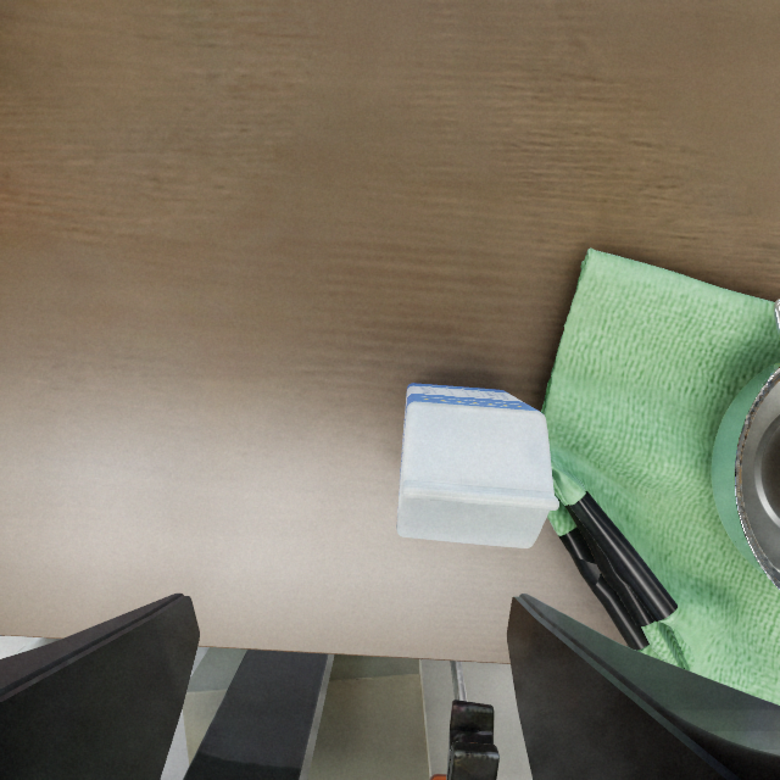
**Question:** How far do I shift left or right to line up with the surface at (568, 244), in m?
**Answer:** 0.074 m to the right

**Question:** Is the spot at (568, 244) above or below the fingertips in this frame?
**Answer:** above

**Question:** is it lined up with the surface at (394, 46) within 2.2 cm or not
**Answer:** no

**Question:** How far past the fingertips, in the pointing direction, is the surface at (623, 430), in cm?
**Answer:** 12.2 cm

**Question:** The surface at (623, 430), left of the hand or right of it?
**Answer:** right

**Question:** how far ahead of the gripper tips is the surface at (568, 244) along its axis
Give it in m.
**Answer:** 0.174 m

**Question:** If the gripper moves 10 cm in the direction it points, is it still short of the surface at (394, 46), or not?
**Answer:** yes

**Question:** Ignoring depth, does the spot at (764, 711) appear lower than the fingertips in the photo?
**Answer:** yes

